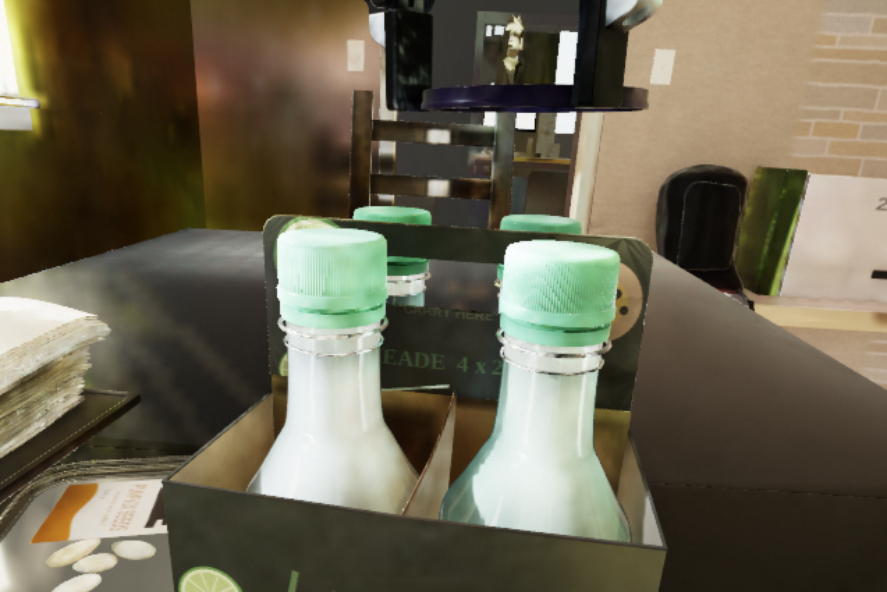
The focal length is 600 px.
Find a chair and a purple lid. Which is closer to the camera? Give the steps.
Chair: pixel (407, 133), depth ≈ 148.9 cm
Purple lid: pixel (469, 102), depth ≈ 21.2 cm
Compare the depths: 21.2 < 148.9
Closer to the camera: purple lid
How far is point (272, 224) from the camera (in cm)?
17.0
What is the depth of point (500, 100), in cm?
20.7
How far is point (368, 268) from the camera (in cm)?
13.3
